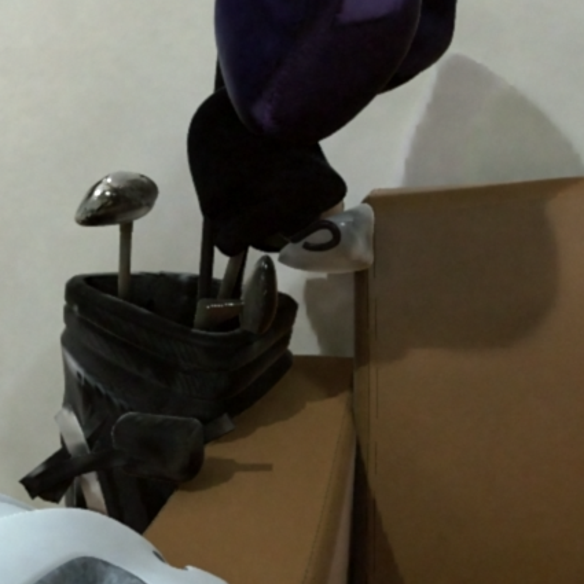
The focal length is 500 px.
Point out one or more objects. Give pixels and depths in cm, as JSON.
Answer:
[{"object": "golf club", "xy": [259, 171], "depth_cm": 25.9}]

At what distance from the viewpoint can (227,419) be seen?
0.28 m

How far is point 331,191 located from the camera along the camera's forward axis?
28.6cm

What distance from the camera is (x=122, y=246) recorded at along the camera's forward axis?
358mm

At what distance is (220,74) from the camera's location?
283 millimetres

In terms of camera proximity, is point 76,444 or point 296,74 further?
point 76,444

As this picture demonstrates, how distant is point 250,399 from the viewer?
0.35 meters

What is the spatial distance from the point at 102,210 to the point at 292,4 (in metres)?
0.18

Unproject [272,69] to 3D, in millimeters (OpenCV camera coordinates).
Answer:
(-9, -105, 223)

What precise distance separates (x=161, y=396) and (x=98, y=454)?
0.247ft

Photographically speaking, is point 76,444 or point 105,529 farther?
point 76,444

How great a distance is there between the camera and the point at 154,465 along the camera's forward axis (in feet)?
0.91

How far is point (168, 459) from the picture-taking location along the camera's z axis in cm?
27.3

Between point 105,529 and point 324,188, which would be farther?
point 324,188

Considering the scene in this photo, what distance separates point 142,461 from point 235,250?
5.67 inches

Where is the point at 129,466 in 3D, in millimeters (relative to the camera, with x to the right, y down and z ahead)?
(-94, 108, 281)

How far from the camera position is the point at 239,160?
0.26 m

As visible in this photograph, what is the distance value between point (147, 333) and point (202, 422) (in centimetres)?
7.1
